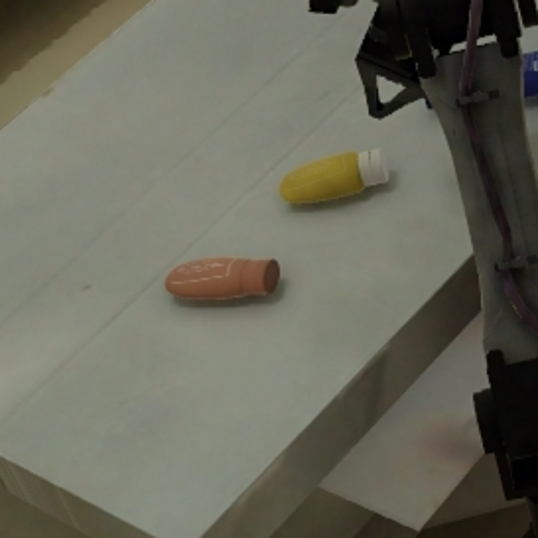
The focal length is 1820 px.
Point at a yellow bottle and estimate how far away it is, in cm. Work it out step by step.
Pixel: (294, 188)
Endpoints: (279, 190), (386, 163)
Apparent span = √((386 - 279)² + (190 - 163)²) = 110 px
True span ≈ 9.9 cm
Distance = focal length × true span / apparent span = 1820 × 9.9 / 110 = 163.8 cm
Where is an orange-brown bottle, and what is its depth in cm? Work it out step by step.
Pixel: (200, 272)
Endpoints: (166, 277), (279, 277)
Apparent span = 279 - 166 = 113 px
True span ≈ 10.2 cm
Distance = focal length × true span / apparent span = 1820 × 10.2 / 113 = 164.3 cm
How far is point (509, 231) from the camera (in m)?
1.112
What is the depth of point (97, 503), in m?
1.420
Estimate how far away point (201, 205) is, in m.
1.677
